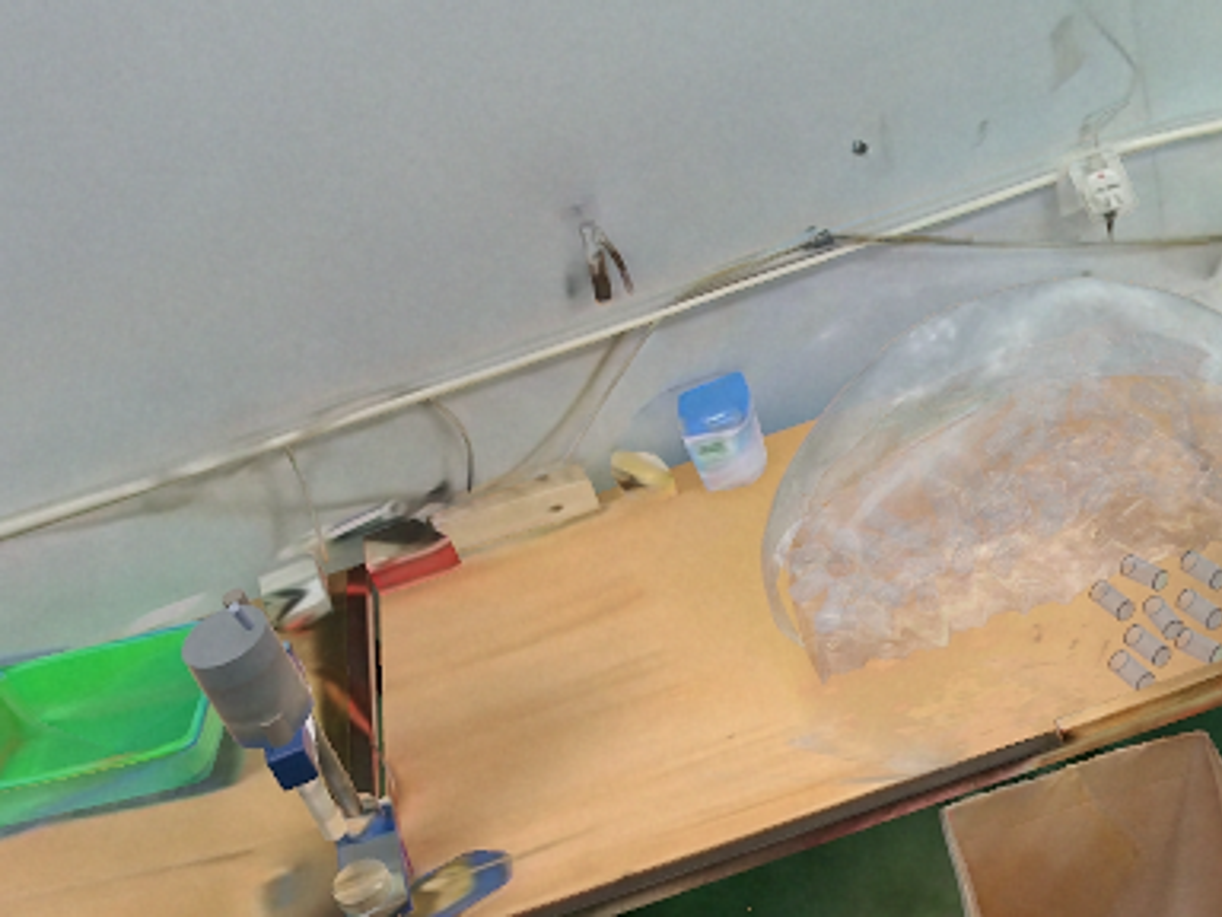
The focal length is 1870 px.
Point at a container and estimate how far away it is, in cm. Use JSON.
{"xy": [701, 425], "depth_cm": 267.4}
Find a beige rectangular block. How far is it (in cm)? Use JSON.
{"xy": [498, 511], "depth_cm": 275.1}
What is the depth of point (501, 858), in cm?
224.8
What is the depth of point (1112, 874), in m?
2.343
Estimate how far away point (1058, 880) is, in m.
2.332
